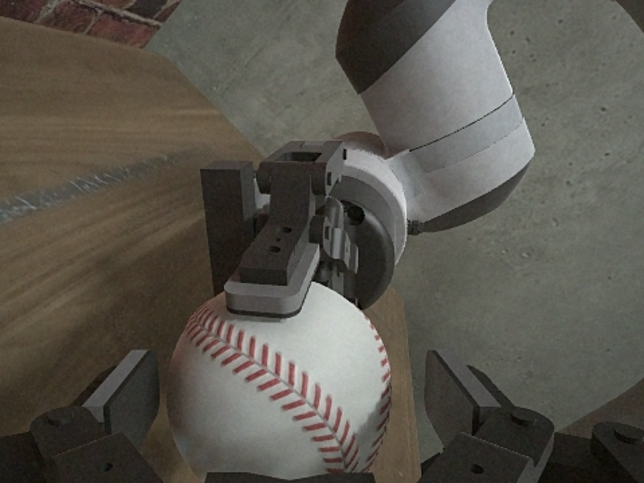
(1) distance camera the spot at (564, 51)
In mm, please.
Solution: 837
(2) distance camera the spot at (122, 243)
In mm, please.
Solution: 397
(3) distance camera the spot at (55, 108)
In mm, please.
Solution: 465
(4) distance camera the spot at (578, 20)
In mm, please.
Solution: 821
